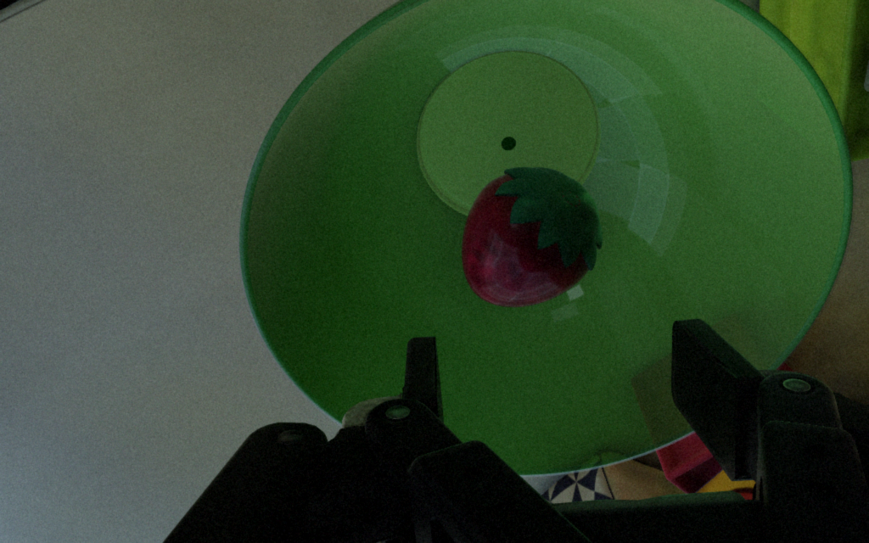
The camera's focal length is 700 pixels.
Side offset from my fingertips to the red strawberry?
Left by 7mm
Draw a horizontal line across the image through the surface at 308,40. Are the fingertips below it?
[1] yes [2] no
1
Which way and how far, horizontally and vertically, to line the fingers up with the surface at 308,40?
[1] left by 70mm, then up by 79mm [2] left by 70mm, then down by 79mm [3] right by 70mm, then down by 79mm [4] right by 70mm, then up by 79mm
1
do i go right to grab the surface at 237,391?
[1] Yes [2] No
2
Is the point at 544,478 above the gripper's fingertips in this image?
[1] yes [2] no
2
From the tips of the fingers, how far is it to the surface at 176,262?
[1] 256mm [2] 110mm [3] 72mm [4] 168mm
4
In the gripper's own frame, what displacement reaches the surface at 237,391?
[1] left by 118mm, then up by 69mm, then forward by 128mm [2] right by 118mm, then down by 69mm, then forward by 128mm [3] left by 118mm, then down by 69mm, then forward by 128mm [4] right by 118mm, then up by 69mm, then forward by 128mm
3
